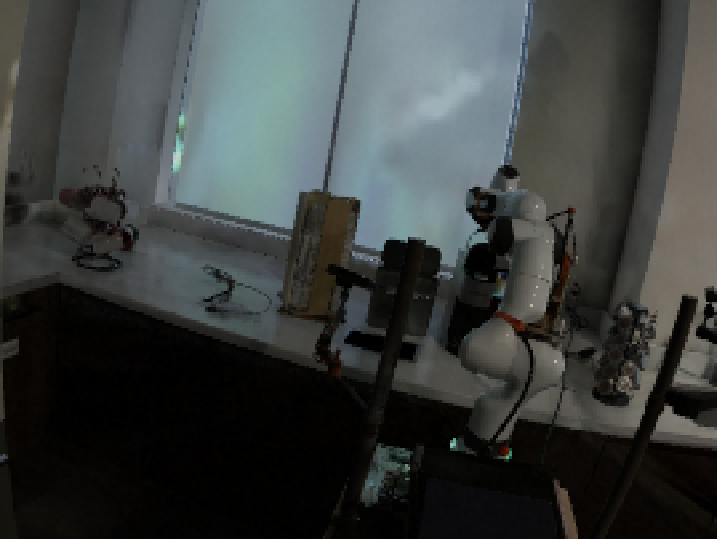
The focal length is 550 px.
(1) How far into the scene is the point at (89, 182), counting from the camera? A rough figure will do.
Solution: About 255cm.
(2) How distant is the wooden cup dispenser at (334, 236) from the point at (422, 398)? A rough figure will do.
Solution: About 67cm.
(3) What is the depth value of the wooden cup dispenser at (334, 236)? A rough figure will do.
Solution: About 201cm.
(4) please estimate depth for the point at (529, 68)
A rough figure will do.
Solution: About 240cm.
